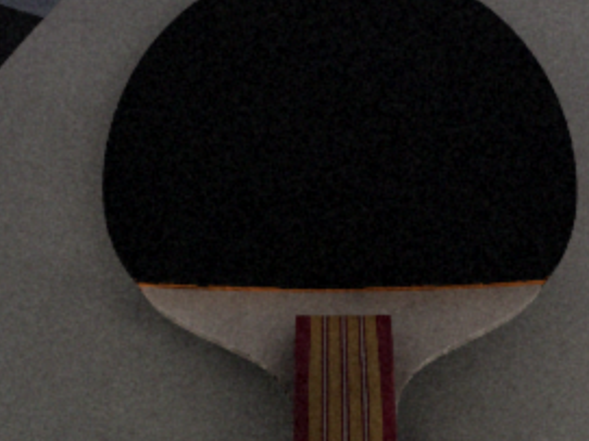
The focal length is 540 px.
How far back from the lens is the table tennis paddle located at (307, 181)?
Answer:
~0.149 m
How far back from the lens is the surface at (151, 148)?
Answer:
~0.158 m
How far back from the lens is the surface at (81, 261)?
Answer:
~0.163 m
